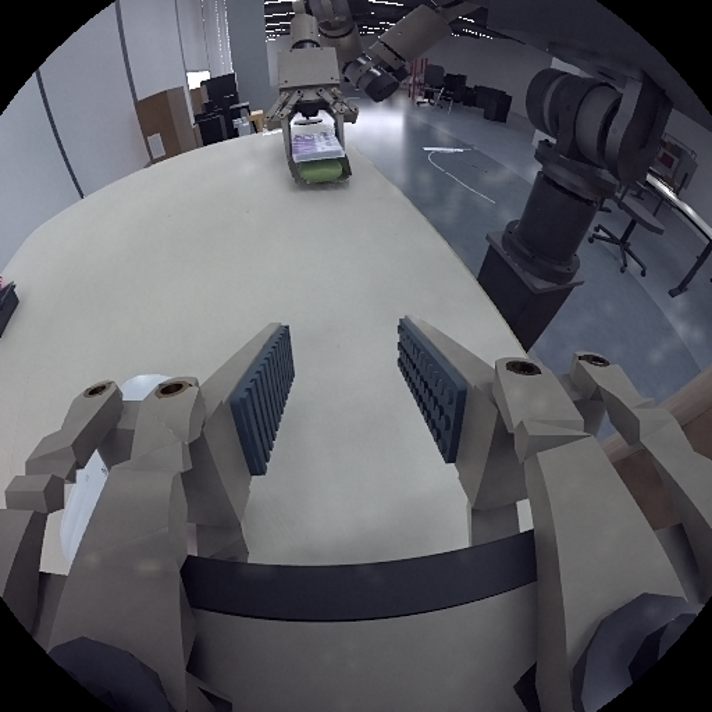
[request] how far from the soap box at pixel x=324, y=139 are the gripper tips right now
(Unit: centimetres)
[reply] 32.8 cm
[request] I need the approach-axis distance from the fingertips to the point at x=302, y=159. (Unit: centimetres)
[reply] 21.1 cm
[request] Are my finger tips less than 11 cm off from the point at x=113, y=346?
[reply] No
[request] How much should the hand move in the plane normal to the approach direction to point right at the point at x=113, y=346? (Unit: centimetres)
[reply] Left by 17.0 cm, down by 1.8 cm
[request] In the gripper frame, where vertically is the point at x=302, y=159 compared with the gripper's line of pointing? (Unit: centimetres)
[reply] Up by 13.4 cm
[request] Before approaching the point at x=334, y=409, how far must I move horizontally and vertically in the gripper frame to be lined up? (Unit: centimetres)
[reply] Left by 0.5 cm, down by 4.2 cm
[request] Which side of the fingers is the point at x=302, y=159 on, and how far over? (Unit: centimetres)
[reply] Left by 3.8 cm
